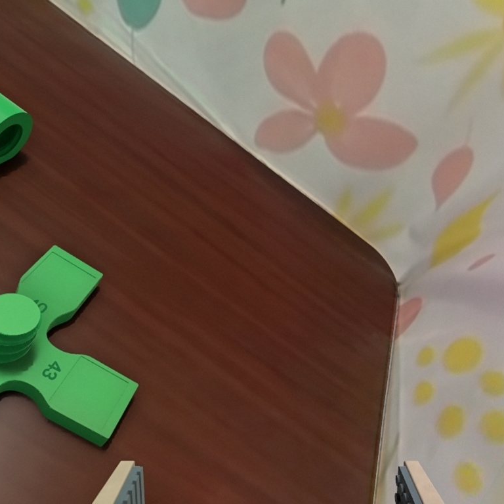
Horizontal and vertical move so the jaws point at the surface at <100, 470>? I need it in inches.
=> left 3.2, down 1.6
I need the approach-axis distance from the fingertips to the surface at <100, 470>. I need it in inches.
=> 2.3
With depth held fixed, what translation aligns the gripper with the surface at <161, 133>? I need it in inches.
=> left 3.9, up 5.2
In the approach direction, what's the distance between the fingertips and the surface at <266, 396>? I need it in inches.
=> 5.5
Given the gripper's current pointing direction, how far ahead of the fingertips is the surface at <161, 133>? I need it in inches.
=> 11.1
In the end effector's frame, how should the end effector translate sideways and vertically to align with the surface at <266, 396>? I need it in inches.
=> left 0.2, down 1.7
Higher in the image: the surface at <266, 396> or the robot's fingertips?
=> the surface at <266, 396>
